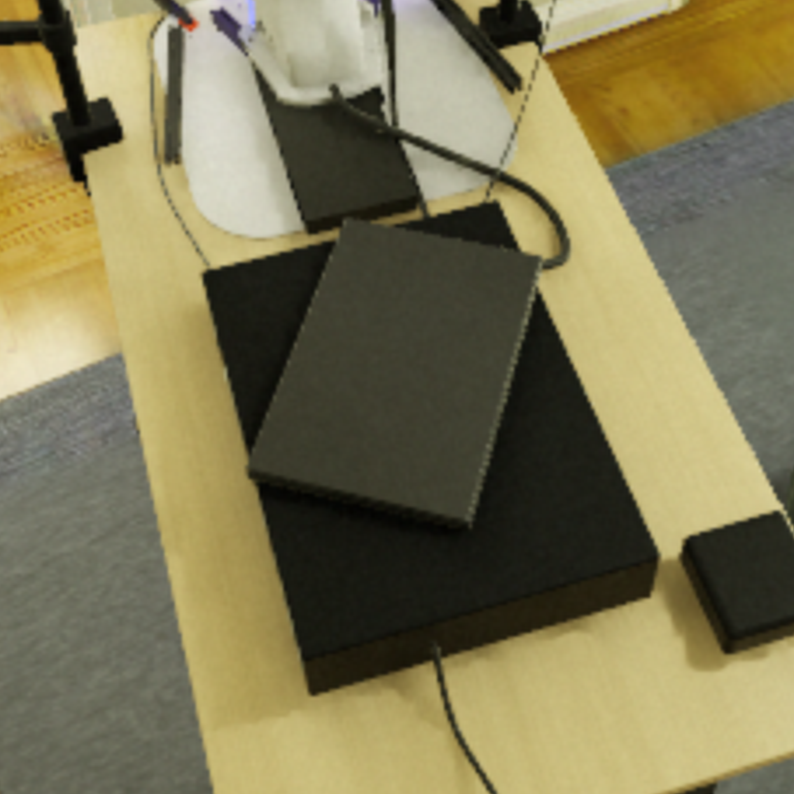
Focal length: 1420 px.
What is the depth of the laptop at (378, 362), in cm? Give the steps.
Real size: about 23.0 cm
Edges: (297, 340), (506, 398)
Size in pixels = sqrt((506 - 297)^2 + (398 - 340)^2) = 217 px
Depth = focal length * real size / size in pixels = 1420 * 23.0 / 217 = 150.5 cm
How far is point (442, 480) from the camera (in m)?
1.39
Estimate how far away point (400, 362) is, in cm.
148.0
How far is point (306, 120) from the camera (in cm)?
181.9
